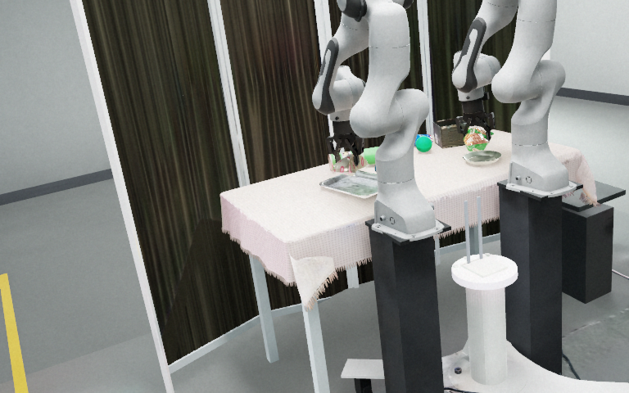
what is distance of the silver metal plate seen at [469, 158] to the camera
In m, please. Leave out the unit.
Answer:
2.4
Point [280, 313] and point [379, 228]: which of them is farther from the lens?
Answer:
point [280, 313]
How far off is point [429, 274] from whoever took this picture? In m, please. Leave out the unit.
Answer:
1.9
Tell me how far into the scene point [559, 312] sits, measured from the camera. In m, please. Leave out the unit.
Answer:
2.2
